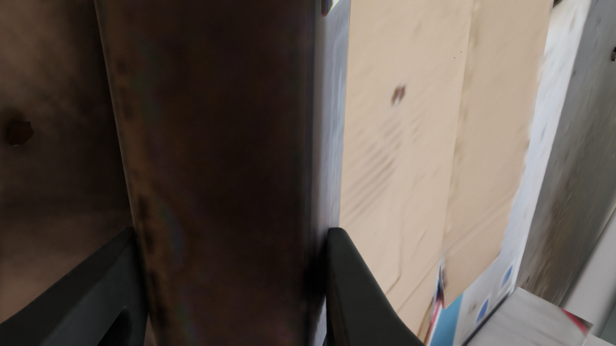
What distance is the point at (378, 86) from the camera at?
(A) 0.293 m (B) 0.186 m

(B)

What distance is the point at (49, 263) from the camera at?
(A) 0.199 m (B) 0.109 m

(B)

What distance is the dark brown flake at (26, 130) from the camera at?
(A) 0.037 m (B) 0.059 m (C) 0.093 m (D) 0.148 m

(C)

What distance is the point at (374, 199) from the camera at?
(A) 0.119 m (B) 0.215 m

(B)

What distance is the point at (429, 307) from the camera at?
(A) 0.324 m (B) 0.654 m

(A)

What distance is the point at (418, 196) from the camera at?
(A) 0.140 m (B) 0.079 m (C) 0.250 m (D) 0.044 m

(C)

